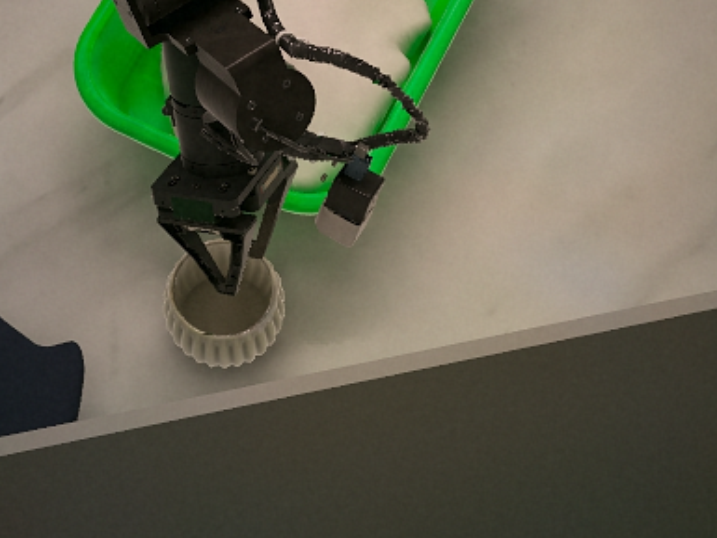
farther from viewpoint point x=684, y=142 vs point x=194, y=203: point x=684, y=142
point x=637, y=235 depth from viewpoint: 1.51 meters
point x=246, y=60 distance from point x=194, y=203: 0.14 meters
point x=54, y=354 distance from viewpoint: 1.39 meters
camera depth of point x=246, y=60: 1.10 meters
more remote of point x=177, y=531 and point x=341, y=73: point x=341, y=73
